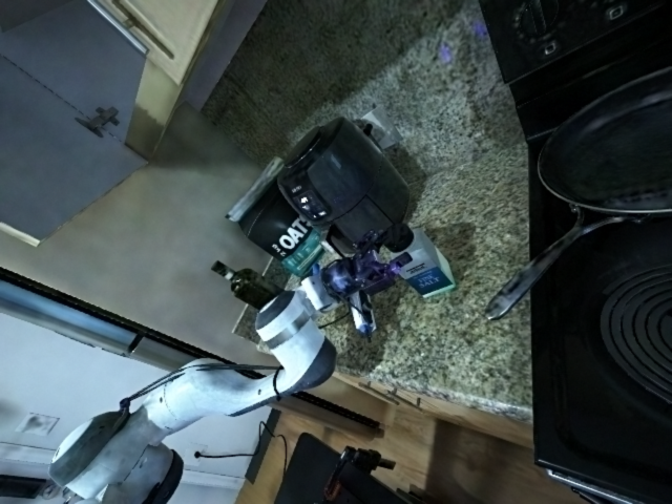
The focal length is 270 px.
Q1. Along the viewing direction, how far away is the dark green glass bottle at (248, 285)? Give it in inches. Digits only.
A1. 29.0

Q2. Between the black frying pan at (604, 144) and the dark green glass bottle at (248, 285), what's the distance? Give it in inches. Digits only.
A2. 31.2

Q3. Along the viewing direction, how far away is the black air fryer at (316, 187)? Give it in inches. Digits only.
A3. 25.4

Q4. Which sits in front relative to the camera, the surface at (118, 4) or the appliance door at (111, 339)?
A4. surface at (118, 4)

